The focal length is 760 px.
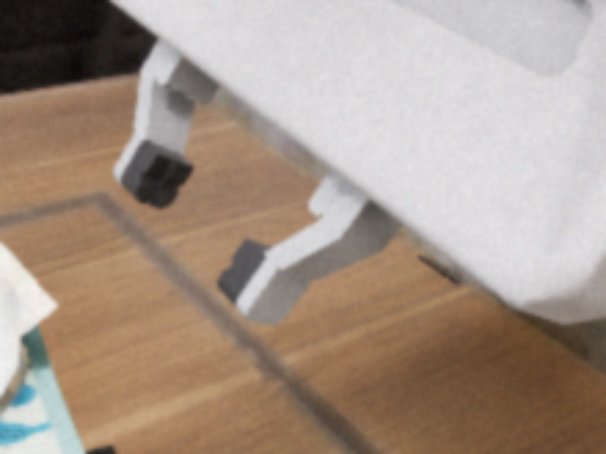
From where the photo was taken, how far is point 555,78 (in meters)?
0.162

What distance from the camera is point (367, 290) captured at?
670mm

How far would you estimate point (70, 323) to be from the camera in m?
0.556

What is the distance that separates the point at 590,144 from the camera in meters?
0.154

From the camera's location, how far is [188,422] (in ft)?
1.643

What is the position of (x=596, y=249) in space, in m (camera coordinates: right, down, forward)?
(0.050, 0.005, 0.150)

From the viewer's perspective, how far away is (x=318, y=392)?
1.814 feet

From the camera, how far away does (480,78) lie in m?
0.170

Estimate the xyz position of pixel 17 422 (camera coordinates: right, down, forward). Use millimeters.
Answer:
(-86, 59, 213)

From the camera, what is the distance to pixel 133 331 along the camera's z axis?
0.564m

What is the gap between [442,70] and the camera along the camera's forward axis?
175mm

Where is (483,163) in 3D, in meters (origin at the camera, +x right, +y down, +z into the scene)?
(0.034, -0.012, 0.165)
